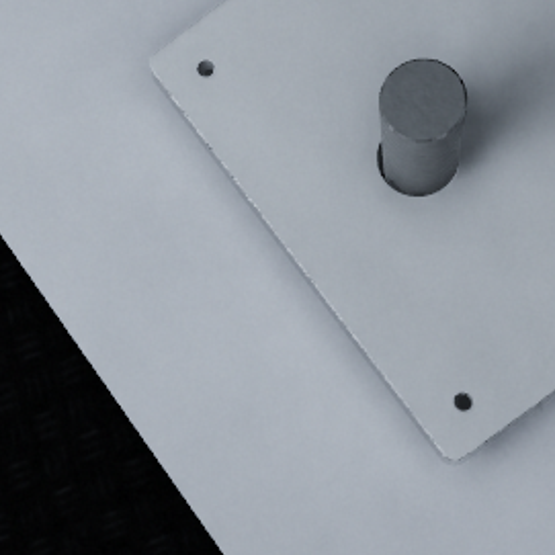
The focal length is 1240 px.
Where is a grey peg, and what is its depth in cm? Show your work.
Location: (420, 117)
Edge pixels: (380, 127), (462, 127)
Size in the image = 462 − 380 = 82 px
Actual size ≈ 1.4 cm
Distance = focal length × actual size / size in the image = 1240 × 1.4 / 82 = 21.2 cm
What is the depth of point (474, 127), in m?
0.260
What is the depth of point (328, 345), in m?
0.266
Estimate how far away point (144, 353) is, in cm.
27.3
